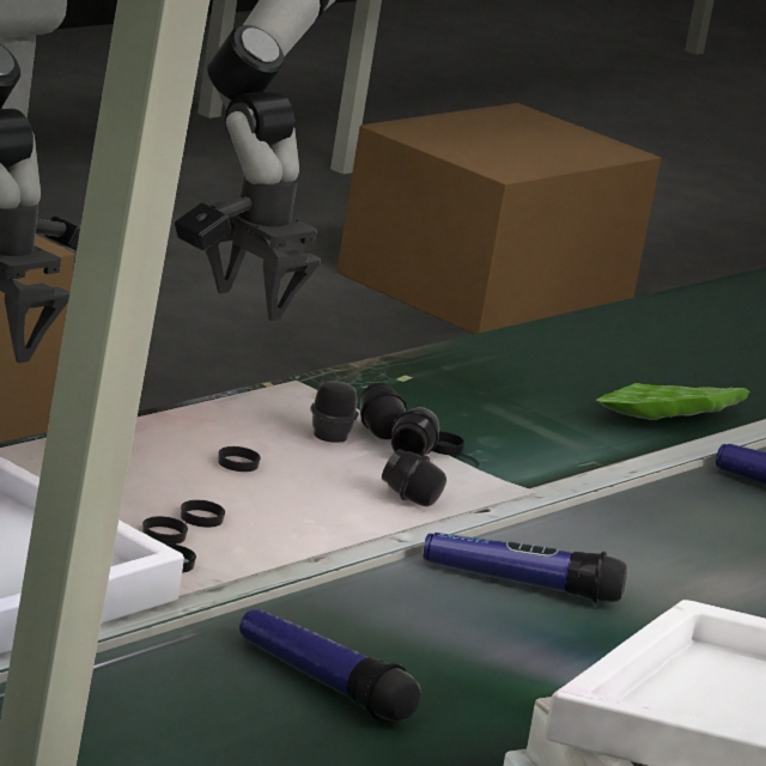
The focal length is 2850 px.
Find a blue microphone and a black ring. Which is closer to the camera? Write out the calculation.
Blue microphone: at (308, 650), depth ≈ 252.3 cm
Black ring: at (251, 467), depth ≈ 293.0 cm
Comparison: 252.3 < 293.0
Closer to the camera: blue microphone
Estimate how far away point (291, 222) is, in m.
2.991
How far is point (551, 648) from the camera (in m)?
2.680
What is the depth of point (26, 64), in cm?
303.7
